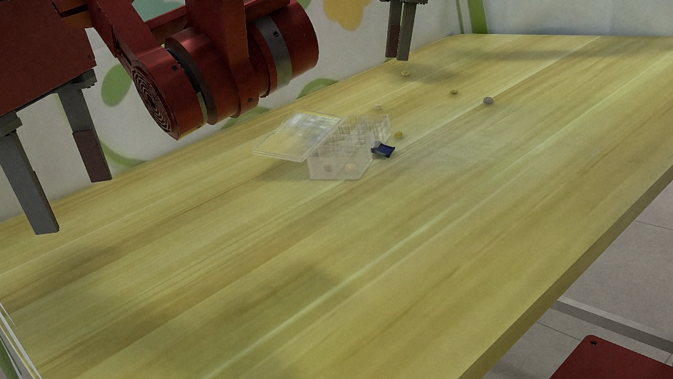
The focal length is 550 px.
the spot at pixel 548,96-the spot at pixel 126,209 closer to camera:
The spot at pixel 126,209
the spot at pixel 218,147-the clear plastic compartment box at 328,141 closer to camera:
The clear plastic compartment box at 328,141
the spot at pixel 417,48-the spot at pixel 271,42 closer to camera:
The spot at pixel 271,42
the spot at pixel 217,257-the spot at pixel 19,79 closer to camera:
The spot at pixel 19,79
